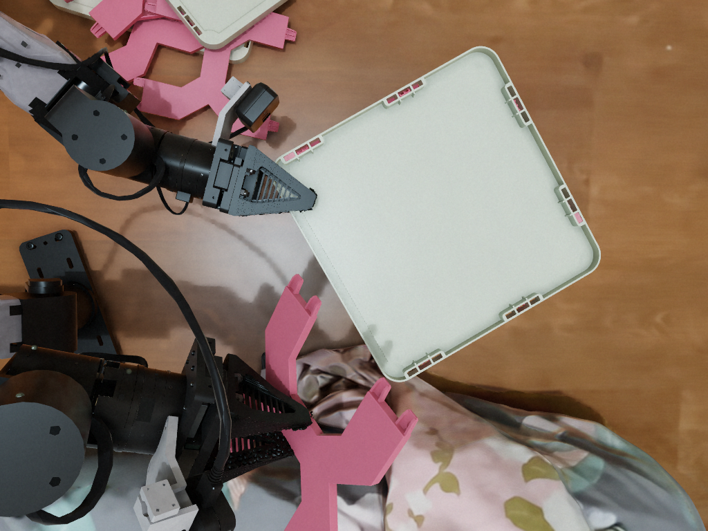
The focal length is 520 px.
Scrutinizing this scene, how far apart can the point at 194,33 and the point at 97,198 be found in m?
0.254

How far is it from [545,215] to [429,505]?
319 mm

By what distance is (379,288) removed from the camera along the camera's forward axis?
1.814 ft

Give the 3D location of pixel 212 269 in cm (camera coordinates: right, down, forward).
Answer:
(-19.7, 0.5, 72.2)

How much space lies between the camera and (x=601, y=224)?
2.497 feet

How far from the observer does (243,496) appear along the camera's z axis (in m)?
0.504

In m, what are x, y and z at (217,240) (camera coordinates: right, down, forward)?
(-0.190, -0.034, 0.719)

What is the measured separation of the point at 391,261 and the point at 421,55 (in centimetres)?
33.9

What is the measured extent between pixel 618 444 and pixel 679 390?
0.254m

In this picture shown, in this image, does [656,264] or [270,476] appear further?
[656,264]

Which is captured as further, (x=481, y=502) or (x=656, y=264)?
(x=656, y=264)

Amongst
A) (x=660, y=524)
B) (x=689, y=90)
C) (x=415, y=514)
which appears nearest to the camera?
(x=415, y=514)

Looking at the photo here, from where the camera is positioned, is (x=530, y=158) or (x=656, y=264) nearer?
(x=530, y=158)

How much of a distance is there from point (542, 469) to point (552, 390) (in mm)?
279

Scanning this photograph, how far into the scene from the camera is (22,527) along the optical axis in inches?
18.67

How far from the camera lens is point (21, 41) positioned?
42.4cm

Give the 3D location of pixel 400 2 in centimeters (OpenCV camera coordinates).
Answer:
(6.4, -36.3, 71.6)

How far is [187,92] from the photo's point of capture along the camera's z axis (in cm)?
67.5

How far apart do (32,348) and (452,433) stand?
0.400 meters

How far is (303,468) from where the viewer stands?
40.3 centimetres

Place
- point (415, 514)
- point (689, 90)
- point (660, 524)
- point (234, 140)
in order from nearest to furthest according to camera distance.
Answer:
point (415, 514) → point (660, 524) → point (234, 140) → point (689, 90)

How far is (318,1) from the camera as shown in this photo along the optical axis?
27.84 inches

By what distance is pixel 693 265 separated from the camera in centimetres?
77.7
